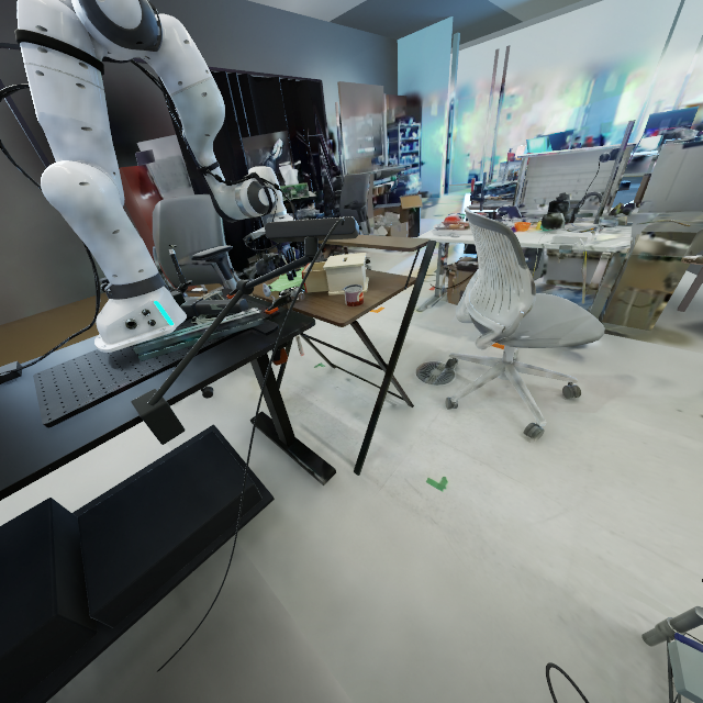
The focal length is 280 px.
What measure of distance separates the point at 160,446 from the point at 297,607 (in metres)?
1.087

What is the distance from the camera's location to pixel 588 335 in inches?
43.09

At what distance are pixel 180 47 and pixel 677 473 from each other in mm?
1997

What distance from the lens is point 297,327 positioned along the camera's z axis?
0.829 m

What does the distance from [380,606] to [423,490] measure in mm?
404

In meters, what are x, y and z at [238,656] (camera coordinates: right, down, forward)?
(-0.324, 0.877, 0.802)

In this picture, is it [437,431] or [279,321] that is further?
[437,431]

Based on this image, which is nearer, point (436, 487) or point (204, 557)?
point (204, 557)

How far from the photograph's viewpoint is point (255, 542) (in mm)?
1044

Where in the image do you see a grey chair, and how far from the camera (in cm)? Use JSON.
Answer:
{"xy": [527, 319], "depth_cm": 122.4}

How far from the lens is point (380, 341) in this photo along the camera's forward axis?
2.064 meters

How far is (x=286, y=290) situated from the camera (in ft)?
3.603

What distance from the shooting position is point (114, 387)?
655mm

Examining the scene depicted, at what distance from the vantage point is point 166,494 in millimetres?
940

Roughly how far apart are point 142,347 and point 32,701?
854 millimetres

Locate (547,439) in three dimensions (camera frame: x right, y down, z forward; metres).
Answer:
(0.873, 0.394, 1.240)

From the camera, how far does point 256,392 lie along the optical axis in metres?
1.754

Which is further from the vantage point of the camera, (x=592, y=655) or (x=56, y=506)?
(x=56, y=506)
